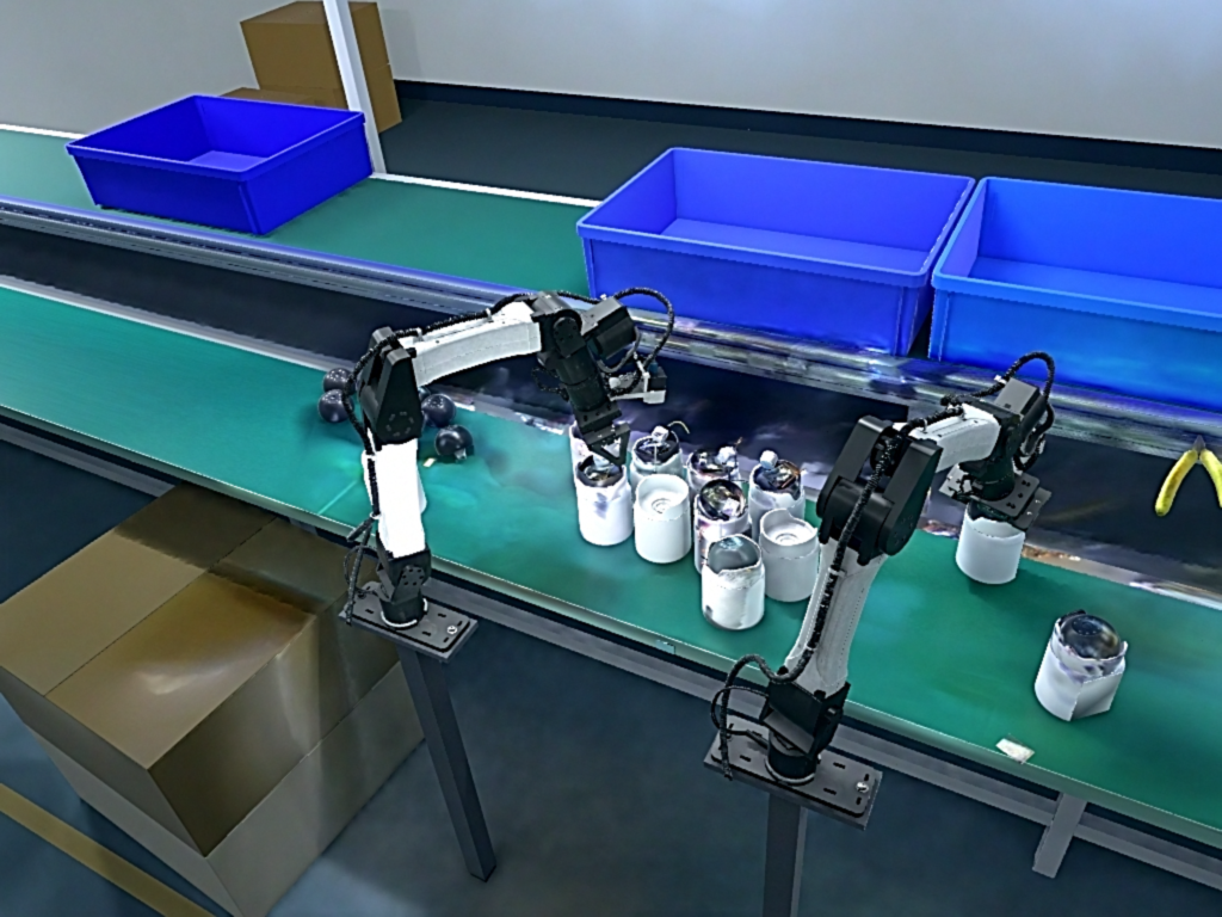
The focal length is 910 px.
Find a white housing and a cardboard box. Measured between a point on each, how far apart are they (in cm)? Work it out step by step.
White housing: at (670, 534), depth ≈ 145.6 cm
Cardboard box: at (279, 839), depth ≈ 181.4 cm
Difference in the image plane ≈ 98.4 cm
Depth difference = 181.4 - 145.6 = 35.8 cm
Total distance = √(difference in the image plane² + depth difference²) = √(98.4² + 35.8²) = 104.7 cm
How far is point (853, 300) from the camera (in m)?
1.435
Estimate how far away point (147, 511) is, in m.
2.016
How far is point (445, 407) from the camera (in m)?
1.829
